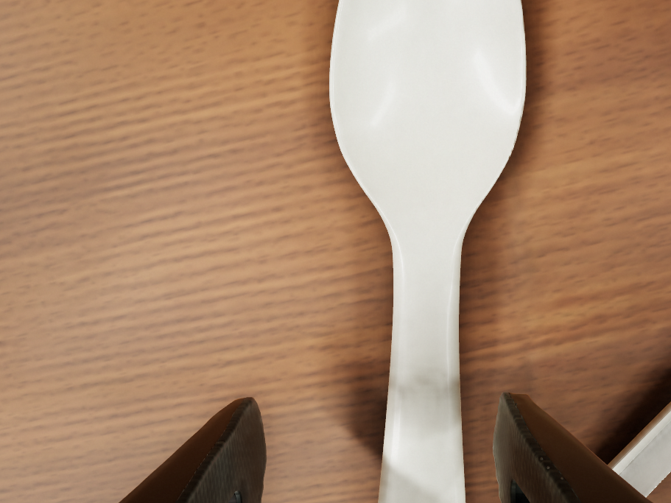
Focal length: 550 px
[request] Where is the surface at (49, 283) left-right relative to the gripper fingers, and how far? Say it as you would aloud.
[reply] seven centimetres left
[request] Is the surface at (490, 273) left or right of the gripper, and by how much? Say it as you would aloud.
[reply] two centimetres right
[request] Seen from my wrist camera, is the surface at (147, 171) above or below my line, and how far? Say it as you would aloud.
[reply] four centimetres up
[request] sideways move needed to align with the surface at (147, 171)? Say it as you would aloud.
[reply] four centimetres left
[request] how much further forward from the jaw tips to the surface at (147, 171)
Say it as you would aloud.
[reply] three centimetres
